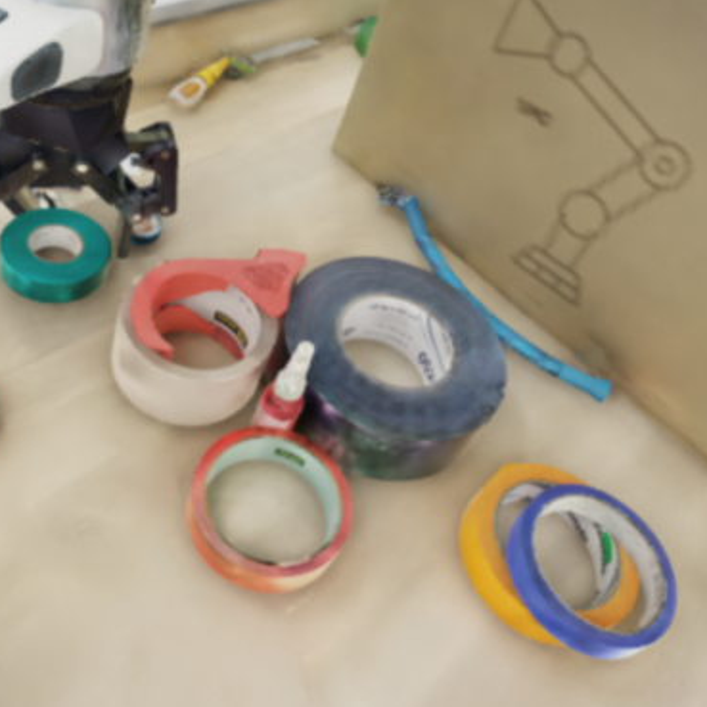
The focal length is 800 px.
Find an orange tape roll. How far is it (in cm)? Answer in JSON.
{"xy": [518, 485], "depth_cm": 49.5}
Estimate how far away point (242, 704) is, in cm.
39.6
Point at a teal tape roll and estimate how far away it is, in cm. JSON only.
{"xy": [79, 227], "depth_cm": 55.7}
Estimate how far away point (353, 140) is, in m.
0.70
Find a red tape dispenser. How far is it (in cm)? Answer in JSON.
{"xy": [175, 276], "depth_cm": 49.7}
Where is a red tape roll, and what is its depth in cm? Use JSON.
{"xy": [244, 571], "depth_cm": 41.9}
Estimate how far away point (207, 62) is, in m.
1.03
